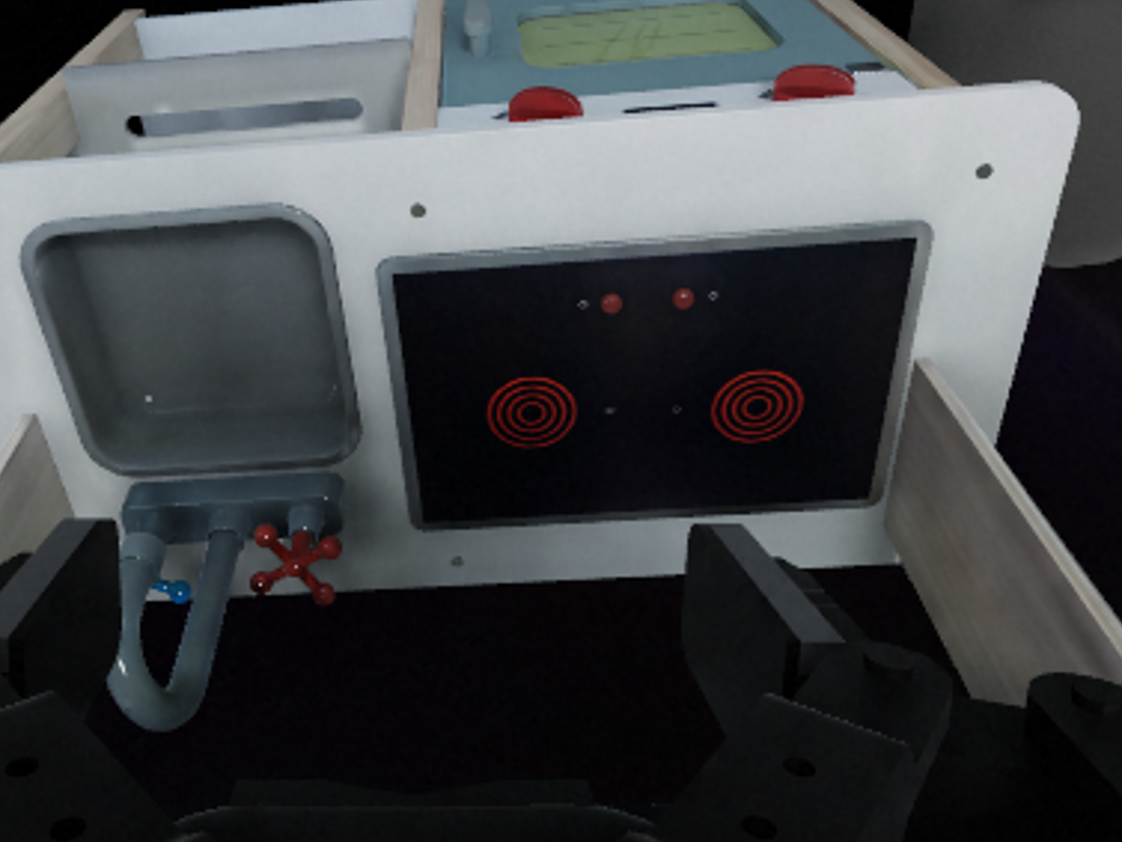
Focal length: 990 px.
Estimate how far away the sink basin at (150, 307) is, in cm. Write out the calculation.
Physical span ≈ 16.2 cm
Edges: (50, 353), (345, 331)
Span in pixels = √((345 − 50)² + (353 − 331)²) = 296 px
Distance = focal length × physical span / span in pixels = 990 × 16.2 / 296 = 54.2 cm
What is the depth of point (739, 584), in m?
0.13
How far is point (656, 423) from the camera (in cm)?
55.9
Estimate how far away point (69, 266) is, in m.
0.55
